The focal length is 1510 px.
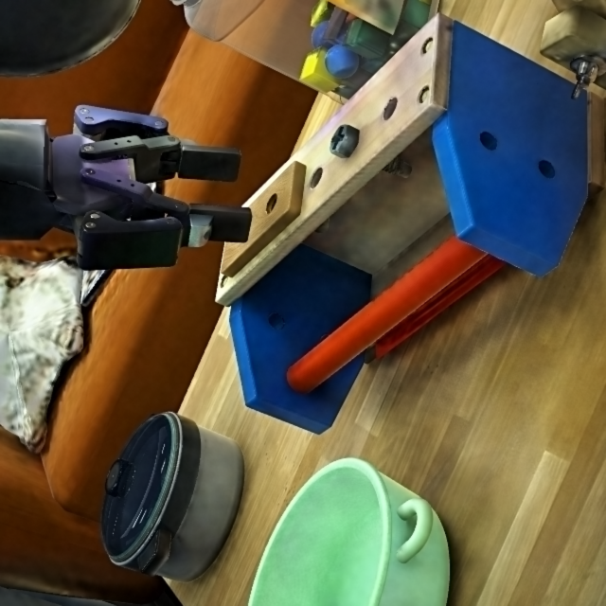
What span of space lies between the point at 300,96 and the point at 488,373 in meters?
1.948

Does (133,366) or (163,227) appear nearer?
(163,227)

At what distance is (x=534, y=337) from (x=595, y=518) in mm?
144

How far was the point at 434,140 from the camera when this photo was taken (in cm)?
82.8

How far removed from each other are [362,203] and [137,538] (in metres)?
0.317

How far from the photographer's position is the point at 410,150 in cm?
95.1

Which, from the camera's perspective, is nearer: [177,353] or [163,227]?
[163,227]

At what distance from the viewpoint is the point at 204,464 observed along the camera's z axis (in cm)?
113.9

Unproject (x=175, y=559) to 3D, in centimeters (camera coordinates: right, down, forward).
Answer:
(-9.6, 19.3, 113.9)

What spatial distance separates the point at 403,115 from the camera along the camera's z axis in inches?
33.32

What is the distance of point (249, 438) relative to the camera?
3.869 feet

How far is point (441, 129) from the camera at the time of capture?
0.824 metres

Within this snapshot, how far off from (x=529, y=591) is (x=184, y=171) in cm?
34.6

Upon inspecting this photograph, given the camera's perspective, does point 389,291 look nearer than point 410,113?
No

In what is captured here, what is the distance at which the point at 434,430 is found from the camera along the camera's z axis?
93.2 centimetres

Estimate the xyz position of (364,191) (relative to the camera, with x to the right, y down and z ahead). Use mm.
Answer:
(40, -73, 990)

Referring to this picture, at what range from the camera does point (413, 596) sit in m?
0.821

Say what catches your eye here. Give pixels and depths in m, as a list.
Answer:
- pot lid (156, 444): 1.144 m
- grey toy bolt (347, 142): 0.886 m
- grey pot (188, 556): 1.138 m
- small wooden block (271, 213): 0.944 m
